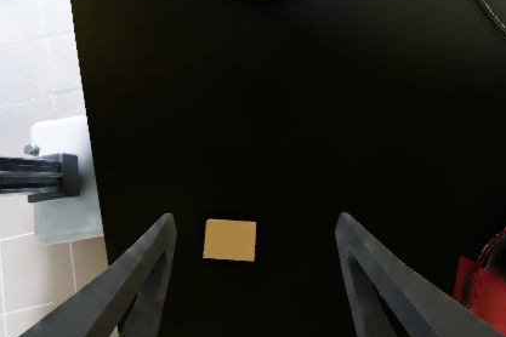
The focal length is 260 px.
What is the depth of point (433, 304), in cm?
6.3
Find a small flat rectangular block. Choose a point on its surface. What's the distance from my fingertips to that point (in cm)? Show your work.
Where the fingertips would meet: pixel (256, 223), depth ~ 11.5 cm
Small flat rectangular block: pixel (242, 239), depth ~ 24.3 cm
Forward = object depth - fingertip depth = 24.3 - 11.5 = 12.8 cm
Right of the fingertips ~ -1.1 cm
Down from the fingertips ~ 5.7 cm
Distance = sqrt(forward**2 + right**2 + down**2) = sqrt(12.8**2 + (-1.1)**2 + 5.7**2) = 14.1 cm
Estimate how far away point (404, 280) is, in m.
0.071
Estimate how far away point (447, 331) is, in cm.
5.6
